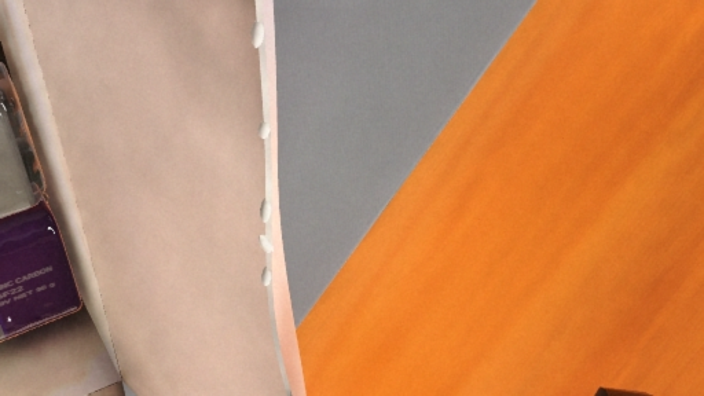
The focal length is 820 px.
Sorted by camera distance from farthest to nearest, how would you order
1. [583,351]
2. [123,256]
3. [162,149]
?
[583,351] → [123,256] → [162,149]

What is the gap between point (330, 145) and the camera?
197 mm

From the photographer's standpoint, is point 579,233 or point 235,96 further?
point 579,233

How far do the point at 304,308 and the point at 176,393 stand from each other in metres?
0.097

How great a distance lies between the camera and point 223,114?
0.079 metres

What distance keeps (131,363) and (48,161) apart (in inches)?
1.44

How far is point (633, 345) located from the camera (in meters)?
0.372

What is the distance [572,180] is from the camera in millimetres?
269

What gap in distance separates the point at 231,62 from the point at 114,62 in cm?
2.4

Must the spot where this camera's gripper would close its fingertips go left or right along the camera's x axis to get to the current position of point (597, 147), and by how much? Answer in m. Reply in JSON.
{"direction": "right", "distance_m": 0.074}

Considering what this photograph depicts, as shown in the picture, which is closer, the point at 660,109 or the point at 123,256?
the point at 123,256

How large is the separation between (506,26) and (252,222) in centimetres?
14.0

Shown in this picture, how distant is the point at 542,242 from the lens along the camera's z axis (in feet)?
0.916

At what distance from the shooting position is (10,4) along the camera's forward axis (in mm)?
113

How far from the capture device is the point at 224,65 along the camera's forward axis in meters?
0.074

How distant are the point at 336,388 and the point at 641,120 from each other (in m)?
0.134

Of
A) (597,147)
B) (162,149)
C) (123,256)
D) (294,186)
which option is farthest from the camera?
(597,147)

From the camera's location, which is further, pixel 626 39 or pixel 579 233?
pixel 579 233

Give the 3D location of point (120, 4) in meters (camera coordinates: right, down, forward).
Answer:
(-0.024, -0.020, 0.083)

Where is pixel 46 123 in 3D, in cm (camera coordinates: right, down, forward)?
(-4.6, -1.1, 12.2)

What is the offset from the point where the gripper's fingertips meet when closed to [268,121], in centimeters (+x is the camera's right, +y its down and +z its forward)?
(-1.2, -2.3, -1.4)

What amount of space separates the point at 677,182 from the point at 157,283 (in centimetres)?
24.8

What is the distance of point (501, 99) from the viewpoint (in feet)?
0.742

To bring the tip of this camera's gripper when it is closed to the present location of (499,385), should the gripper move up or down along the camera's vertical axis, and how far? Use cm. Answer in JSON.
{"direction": "down", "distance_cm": 5.6}

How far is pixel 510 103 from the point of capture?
229mm

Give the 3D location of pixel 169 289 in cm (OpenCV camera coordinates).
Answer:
(-2.5, 1.3, 11.2)

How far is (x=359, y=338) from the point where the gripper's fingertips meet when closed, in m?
0.182
